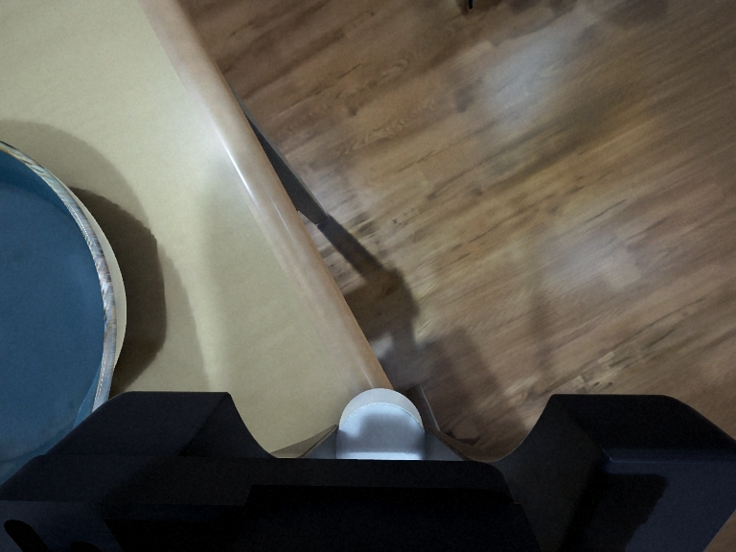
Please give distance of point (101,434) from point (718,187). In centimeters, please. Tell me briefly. Straight-line distance, point (101,434) to point (718,187): 147.0 cm.
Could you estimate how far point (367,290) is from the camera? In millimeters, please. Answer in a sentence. The distance between the lens and point (367,290) is 917 mm.
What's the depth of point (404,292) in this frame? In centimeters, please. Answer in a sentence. From the lens, point (404,292) is about 91.3 cm away.
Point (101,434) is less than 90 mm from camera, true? Yep.
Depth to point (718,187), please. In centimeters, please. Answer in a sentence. The z-distance from the camera to point (718,187) is 88.1 cm.
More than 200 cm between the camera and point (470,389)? Nope.
